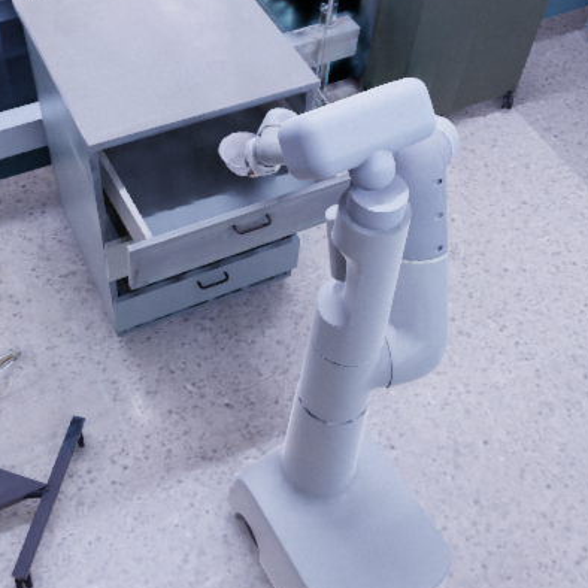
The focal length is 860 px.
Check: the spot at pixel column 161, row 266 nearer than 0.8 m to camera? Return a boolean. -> false
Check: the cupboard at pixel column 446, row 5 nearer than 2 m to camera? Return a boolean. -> false
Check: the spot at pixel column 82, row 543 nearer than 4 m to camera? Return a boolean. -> true
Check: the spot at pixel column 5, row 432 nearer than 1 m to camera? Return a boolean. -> false
